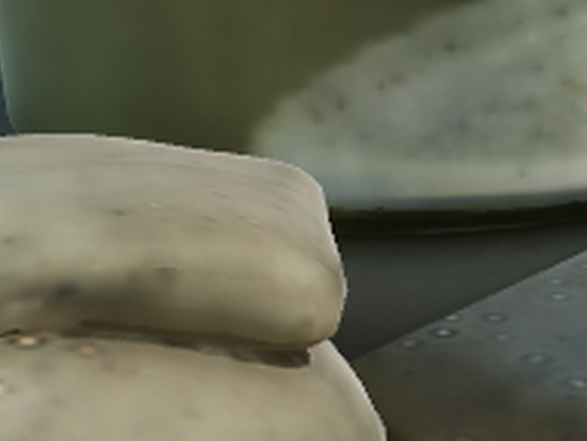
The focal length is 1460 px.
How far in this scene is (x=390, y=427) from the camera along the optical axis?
190 mm

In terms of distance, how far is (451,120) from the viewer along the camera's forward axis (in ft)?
0.88

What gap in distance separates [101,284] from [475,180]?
0.434ft

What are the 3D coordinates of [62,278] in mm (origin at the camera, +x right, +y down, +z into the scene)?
(-24, 6, 152)

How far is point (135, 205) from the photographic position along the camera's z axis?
16.3cm

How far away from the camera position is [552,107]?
270 millimetres

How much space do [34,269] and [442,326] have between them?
0.09 m

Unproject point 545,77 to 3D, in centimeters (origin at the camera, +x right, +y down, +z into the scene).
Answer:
(4.6, -2.6, 26.8)

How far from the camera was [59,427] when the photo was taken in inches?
5.59

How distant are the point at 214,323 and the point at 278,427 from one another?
0.01m

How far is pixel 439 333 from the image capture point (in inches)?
8.62

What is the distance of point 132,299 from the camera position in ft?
0.51

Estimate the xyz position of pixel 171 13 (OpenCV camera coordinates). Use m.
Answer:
(-0.023, -0.039, 0.274)

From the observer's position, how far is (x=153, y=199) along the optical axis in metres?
0.17

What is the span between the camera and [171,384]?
151 millimetres
